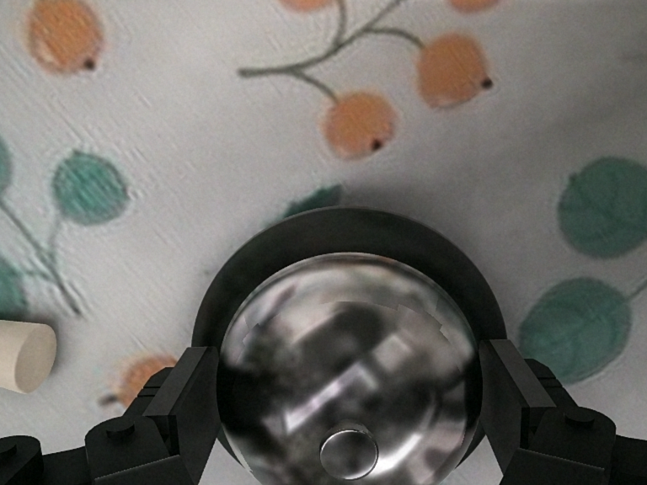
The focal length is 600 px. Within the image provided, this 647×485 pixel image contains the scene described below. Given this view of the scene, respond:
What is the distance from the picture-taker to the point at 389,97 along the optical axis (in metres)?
0.167

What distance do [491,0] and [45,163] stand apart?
0.134 meters

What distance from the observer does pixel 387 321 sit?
12.7 centimetres

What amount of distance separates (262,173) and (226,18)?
0.044 m

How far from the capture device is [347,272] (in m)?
0.134

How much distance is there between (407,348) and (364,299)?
0.045 ft

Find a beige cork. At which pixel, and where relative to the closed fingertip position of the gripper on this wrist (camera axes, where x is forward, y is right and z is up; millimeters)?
(29, 361), offset (21, -90, 1)

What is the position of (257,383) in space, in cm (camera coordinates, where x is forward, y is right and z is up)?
(12.9, -1.4, -3.0)

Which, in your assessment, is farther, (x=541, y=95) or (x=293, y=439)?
(x=541, y=95)

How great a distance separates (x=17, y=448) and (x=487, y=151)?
5.27 inches

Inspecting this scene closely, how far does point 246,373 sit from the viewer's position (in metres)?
0.131

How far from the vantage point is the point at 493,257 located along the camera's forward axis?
6.90 inches

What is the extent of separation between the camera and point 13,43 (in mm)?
168

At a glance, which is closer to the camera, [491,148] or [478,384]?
[478,384]

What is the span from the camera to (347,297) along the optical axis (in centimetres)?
12.9

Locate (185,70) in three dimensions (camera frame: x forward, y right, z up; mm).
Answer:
(168, -38, 48)

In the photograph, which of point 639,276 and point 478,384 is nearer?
point 478,384

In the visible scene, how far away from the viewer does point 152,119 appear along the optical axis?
171mm
